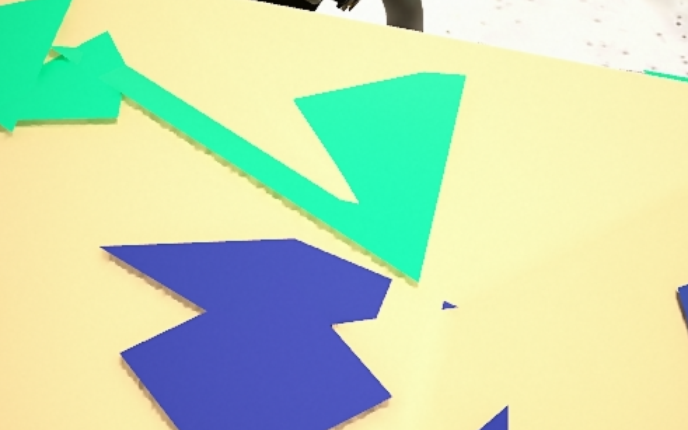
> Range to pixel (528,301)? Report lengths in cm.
35.2 cm
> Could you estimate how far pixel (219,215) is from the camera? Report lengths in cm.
34.9 cm
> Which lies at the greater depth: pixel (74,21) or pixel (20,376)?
pixel (74,21)
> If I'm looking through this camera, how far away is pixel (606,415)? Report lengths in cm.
35.4 cm
